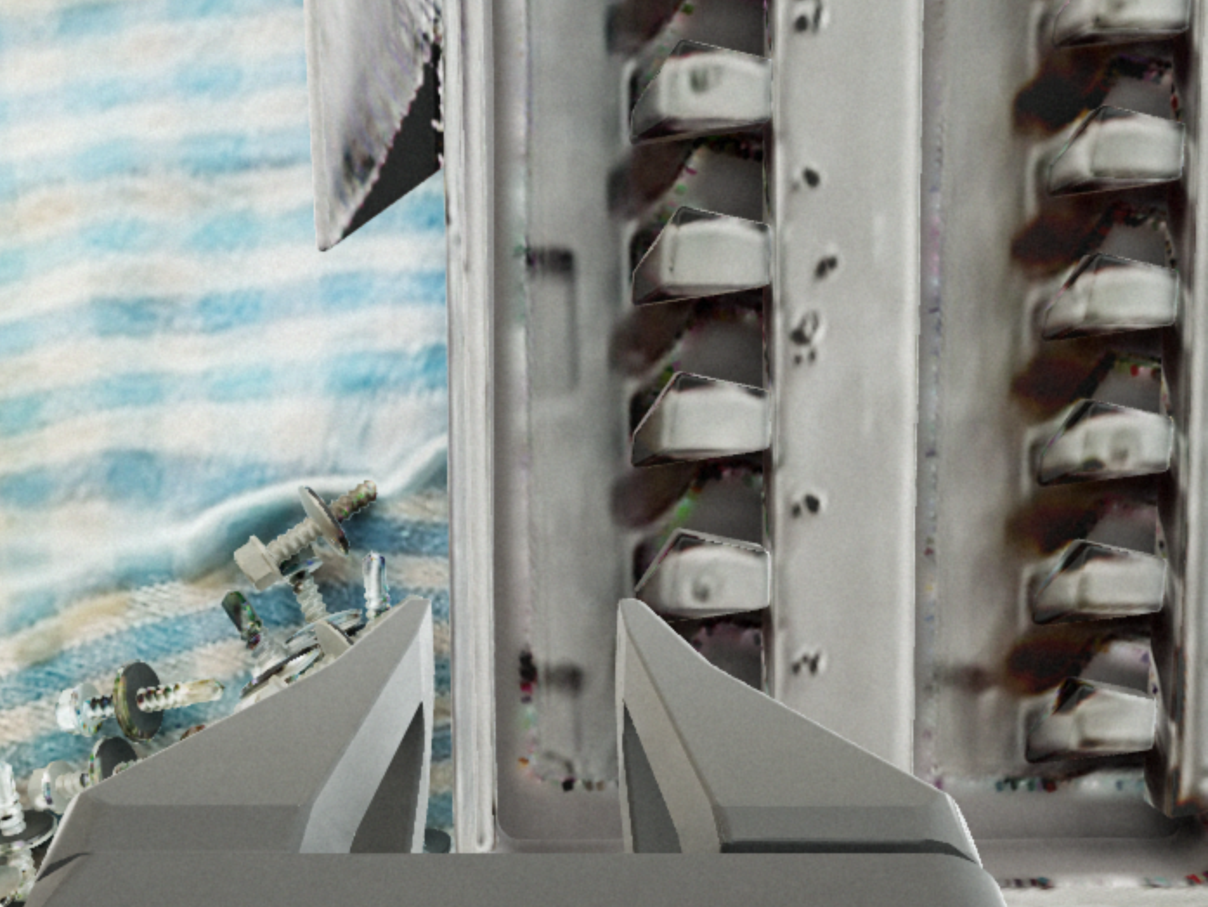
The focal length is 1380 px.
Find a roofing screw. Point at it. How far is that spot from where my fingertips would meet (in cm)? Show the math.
Where the fingertips would meet: at (524, 639), depth ≈ 18.1 cm
Roofing screw: at (75, 710), depth ≈ 22.6 cm
Ahead = object depth - fingertip depth = 22.6 - 18.1 = 4.5 cm
Right of the fingertips ≈ -7.4 cm
Down from the fingertips ≈ 1.7 cm
Distance = √(ahead² + right² + down²) = √(4.5² + (-7.4)² + 1.7²) = 8.8 cm
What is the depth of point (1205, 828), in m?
0.217
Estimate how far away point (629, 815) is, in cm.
16.2
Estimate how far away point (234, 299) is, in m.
0.232
